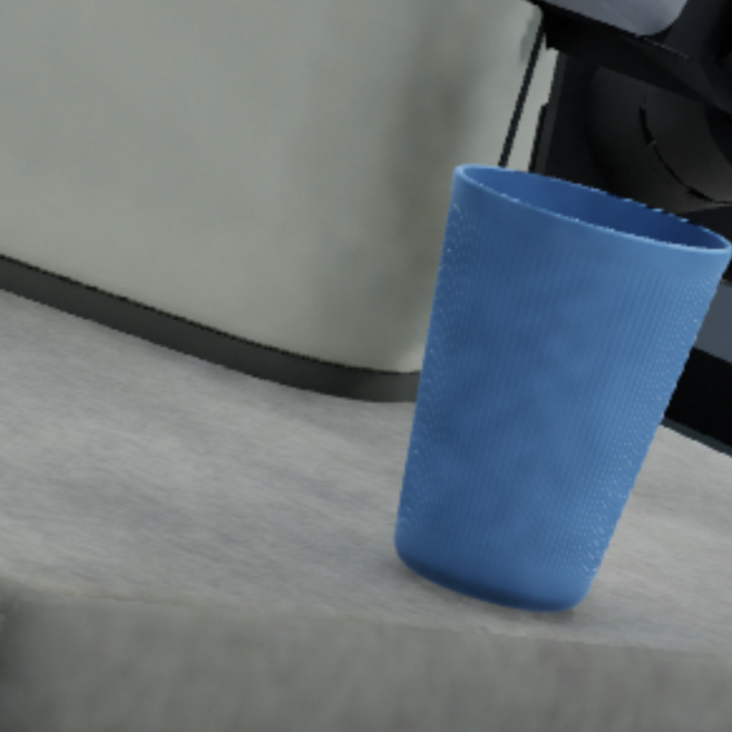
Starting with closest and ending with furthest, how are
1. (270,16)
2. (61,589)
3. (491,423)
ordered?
1. (61,589)
2. (491,423)
3. (270,16)

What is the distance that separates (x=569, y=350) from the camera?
1.75 m

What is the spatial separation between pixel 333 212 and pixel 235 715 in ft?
1.22

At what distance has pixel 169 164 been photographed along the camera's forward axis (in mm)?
2031

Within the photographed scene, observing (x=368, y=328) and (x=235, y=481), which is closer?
(x=235, y=481)

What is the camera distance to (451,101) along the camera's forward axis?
2.02 m

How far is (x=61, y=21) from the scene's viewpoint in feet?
6.70

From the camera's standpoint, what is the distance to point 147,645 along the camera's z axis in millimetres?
1647

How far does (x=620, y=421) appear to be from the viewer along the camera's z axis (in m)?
1.76

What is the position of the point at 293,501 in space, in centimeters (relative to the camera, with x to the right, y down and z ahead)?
(-2.1, 3.9, 183.6)

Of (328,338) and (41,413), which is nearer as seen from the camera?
(41,413)

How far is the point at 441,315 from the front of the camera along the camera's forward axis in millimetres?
1768

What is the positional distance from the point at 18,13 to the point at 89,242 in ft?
0.26

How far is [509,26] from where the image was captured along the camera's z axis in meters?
2.03

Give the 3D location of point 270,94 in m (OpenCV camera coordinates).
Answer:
(-0.030, -0.086, 2.017)

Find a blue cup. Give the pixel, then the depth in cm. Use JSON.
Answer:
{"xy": [577, 391], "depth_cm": 174.9}

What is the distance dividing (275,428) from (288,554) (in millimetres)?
192

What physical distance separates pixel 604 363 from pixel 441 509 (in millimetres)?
63
